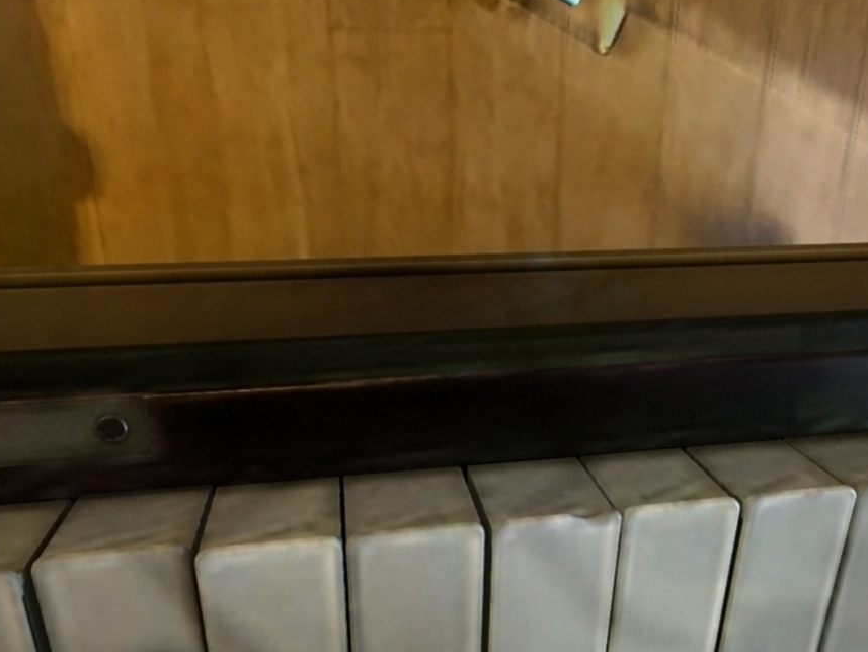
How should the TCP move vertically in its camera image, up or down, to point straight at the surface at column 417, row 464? Up
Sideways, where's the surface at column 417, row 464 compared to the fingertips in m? Left 0.006 m
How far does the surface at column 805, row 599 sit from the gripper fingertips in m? 0.070 m
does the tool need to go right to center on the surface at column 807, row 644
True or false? True
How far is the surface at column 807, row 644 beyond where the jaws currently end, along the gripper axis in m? 0.009 m
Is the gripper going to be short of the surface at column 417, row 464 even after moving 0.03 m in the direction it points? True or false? False
